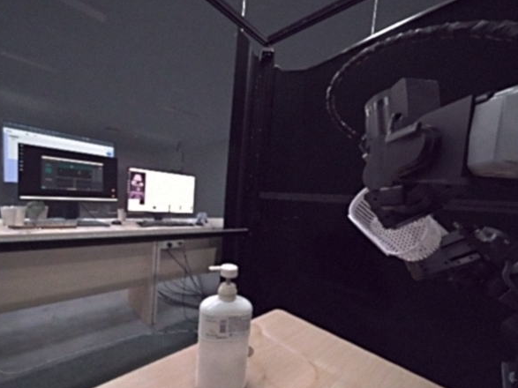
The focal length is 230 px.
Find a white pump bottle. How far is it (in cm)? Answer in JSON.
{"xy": [222, 339], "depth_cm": 43.1}
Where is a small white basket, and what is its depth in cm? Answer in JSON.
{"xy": [429, 227], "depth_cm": 36.1}
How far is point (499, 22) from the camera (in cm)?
16.4
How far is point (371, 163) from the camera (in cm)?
27.1
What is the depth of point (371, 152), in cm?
27.3
